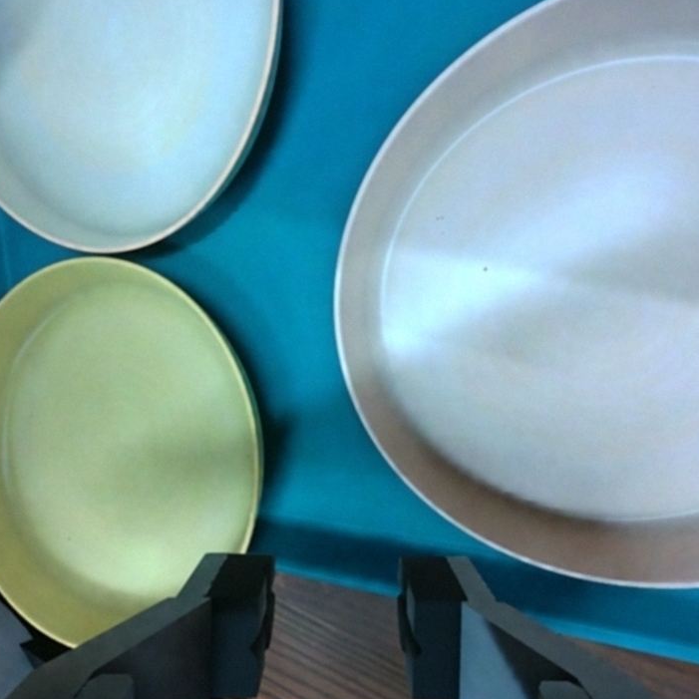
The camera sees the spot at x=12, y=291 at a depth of 7.2in.
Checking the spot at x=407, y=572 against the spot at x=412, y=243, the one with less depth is the spot at x=407, y=572.
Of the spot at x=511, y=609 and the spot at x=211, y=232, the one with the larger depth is the spot at x=211, y=232.
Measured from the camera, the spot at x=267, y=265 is 6.6in away.
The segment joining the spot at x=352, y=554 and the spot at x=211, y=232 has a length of 6.4in.
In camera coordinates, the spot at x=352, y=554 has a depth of 6.5in.
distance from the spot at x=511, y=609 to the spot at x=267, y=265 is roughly 5.9in
